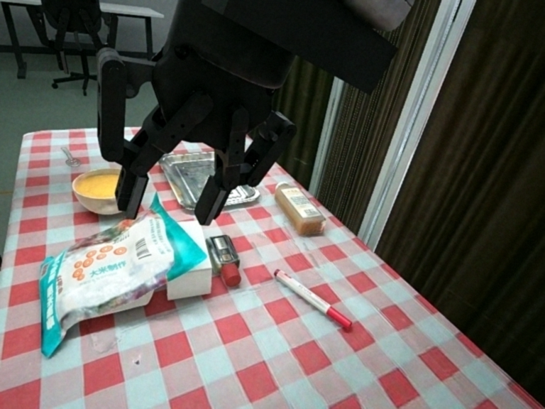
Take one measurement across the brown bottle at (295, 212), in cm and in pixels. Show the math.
Physical size ≈ 6.3 cm
Edge pixels: (287, 219), (310, 201)
Size in pixels = √((310 − 287)² + (219 − 201)²) = 29 px
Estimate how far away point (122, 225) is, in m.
0.516
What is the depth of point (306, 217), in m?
0.646
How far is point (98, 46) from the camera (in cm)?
58.8
